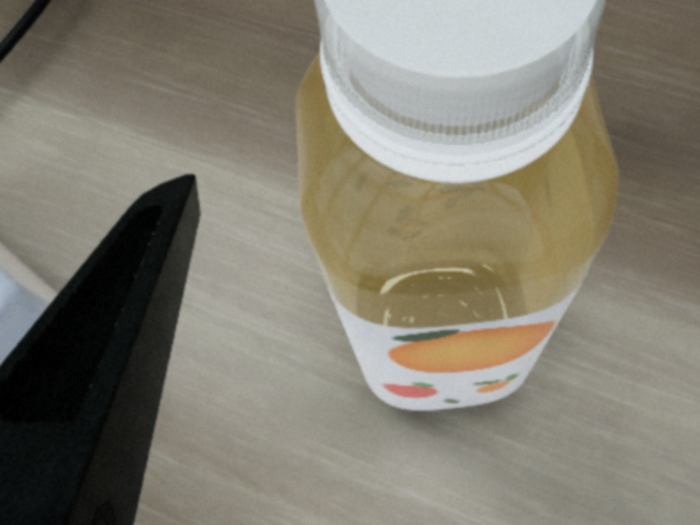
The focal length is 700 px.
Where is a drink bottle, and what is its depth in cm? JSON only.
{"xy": [465, 222], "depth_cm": 11.3}
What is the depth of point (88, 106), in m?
0.304
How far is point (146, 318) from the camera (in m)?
0.095
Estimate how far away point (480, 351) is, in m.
0.164
